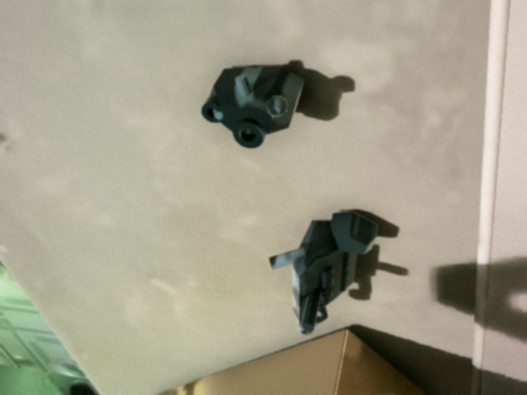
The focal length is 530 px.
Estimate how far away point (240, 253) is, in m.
0.143
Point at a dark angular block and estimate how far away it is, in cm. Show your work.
Location: (315, 257)
Opposite edges: (292, 293), (370, 220)
Span in the image = √((370 - 292)² + (293 - 220)²) = 107 px
True span ≈ 2.4 cm
Depth = focal length × true span / span in the image = 530 × 2.4 / 107 = 11.9 cm
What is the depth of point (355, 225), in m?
0.118
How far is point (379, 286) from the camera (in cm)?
13.7
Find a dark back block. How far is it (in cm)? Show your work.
Location: (275, 99)
Opposite edges: (215, 82), (291, 121)
Span in the image = √((291 - 215)² + (121 - 82)²) = 85 px
True span ≈ 1.6 cm
Depth = focal length × true span / span in the image = 530 × 1.6 / 85 = 10.0 cm
